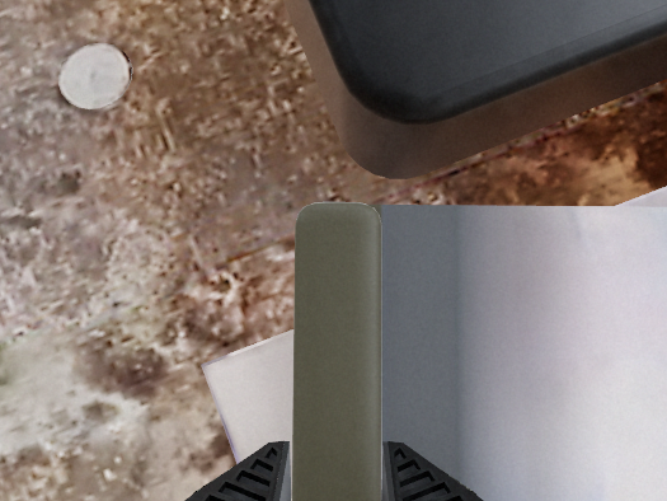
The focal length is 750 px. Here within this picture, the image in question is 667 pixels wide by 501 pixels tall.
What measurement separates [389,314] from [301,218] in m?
0.030

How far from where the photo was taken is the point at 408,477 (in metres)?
0.142

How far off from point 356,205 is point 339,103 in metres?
0.543

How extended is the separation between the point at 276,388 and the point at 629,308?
8.3cm

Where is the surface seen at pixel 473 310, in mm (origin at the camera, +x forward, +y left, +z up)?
(169, -32, -14)

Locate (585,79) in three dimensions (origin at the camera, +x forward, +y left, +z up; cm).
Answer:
(67.3, -22.7, 15.4)

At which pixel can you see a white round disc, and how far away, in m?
(102, 74), 0.936 m

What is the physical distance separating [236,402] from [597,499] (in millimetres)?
84

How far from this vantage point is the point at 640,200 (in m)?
0.178

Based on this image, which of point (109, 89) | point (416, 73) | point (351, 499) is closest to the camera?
point (351, 499)

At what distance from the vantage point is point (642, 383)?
0.547 feet

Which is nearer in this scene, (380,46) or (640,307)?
(640,307)

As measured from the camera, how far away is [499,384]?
16.7cm

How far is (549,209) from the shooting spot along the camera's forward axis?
17.2cm

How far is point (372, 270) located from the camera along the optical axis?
0.167 m

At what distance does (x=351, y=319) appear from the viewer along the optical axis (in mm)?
164

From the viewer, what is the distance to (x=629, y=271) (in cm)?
17.0

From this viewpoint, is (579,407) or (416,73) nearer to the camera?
(579,407)
